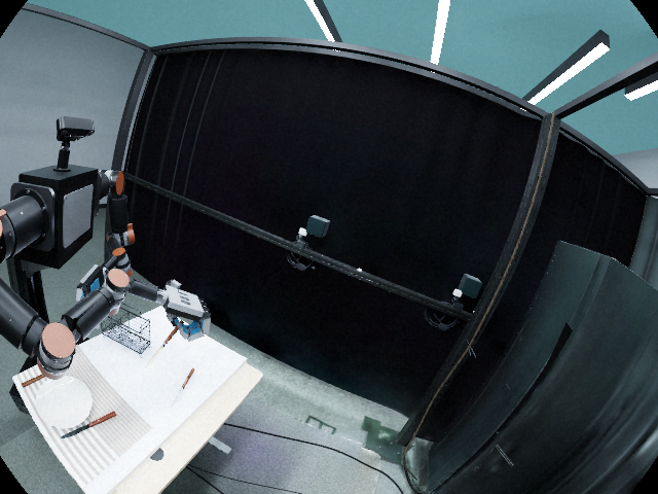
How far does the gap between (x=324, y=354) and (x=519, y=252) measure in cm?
133.6

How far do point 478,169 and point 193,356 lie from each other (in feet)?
5.28

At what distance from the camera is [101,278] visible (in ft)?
2.58

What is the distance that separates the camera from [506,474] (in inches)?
32.88

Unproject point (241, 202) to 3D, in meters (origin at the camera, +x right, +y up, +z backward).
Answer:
(-0.582, 0.296, -1.695)

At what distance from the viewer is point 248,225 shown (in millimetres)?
1541

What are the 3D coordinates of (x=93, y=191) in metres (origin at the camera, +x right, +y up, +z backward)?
(-0.889, 0.207, -0.720)

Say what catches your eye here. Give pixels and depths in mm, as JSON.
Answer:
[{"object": "white round plate", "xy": [76, 403], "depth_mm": 436}, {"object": "striped placemat", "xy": [105, 442], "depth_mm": 400}]

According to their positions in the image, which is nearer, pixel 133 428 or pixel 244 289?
pixel 133 428

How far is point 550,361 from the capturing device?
2.489 ft

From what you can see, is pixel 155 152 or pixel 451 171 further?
pixel 155 152

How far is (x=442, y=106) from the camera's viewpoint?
49.03 inches

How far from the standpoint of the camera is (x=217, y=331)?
206.9cm

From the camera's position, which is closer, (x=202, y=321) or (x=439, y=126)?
(x=202, y=321)

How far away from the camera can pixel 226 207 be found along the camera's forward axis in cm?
171.9

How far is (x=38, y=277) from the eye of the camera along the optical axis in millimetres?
634

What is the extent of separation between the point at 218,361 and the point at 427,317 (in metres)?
1.10

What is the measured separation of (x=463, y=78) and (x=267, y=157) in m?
1.22
